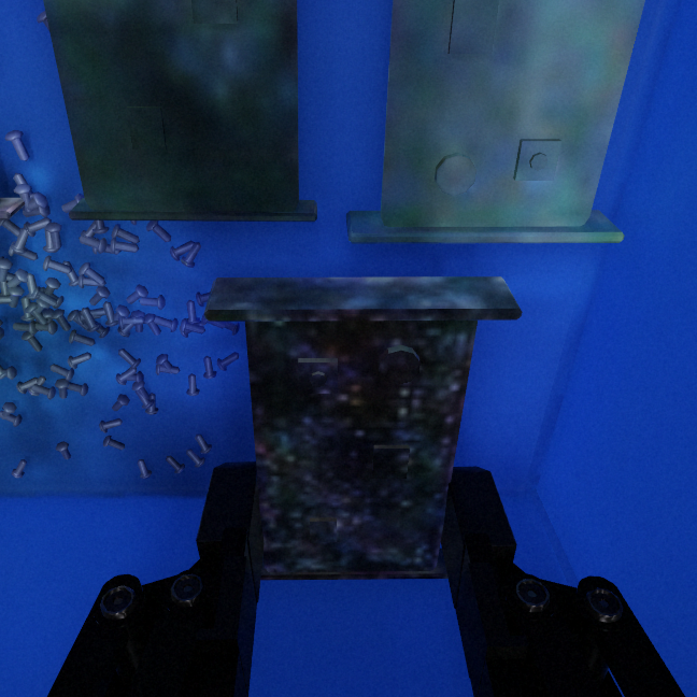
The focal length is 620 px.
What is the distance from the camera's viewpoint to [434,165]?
98 millimetres

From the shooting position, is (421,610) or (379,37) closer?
(379,37)

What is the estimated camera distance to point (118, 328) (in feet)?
0.38

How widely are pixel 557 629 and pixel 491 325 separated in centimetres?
5.8

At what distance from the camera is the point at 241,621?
0.09 metres

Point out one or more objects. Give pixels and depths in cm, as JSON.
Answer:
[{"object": "rectangular metal plate", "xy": [470, 107], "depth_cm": 9.3}]

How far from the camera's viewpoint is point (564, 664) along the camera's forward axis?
0.08 metres

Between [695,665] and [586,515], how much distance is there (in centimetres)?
3.5

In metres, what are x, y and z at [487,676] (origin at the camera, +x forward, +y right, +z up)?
(0.084, 0.019, -0.045)

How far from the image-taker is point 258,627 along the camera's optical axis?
0.12 metres

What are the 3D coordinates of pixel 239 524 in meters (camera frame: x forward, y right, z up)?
(0.099, -0.018, -0.029)

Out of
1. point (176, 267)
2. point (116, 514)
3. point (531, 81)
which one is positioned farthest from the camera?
point (116, 514)

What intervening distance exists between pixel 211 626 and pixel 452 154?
80mm

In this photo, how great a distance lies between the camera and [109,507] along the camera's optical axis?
14.0 centimetres

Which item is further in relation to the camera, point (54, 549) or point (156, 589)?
point (54, 549)

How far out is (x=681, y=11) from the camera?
9.3 centimetres

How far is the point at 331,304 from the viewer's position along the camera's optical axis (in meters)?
0.09

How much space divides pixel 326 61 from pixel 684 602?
9.9cm
